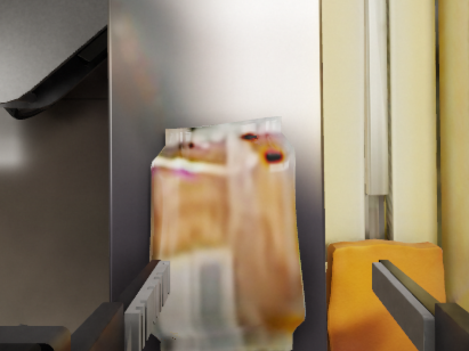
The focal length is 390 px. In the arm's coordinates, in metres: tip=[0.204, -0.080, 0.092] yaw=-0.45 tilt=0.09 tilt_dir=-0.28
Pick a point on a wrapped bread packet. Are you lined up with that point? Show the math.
Wrapped bread packet: pixel (195, 185)
Going straight down, the gripper lands at: (259, 249)
Gap right in the picture ~ -0.030 m
Gap up in the picture ~ 0.030 m
Picture right, in the arm's axes = (cos(yaw), sin(yaw)) = (cos(-0.45), sin(-0.45)) = (0.900, -0.435)
Picture up, in the arm's axes = (-sin(yaw), cos(yaw)) = (0.435, 0.900)
Move = gap right * picture right + gap up * picture up = -0.030 * (0.900, -0.435) + 0.030 * (0.435, 0.900) = (-0.014, 0.040) m
New position = tip + move = (0.204, -0.080) + (-0.014, 0.040) = (0.190, -0.040) m
Distance to move = sqrt((-0.014)**2 + 0.040**2) = 0.042 m
Lined up (within 0.02 m)? 0.042 >= 0.02, so no
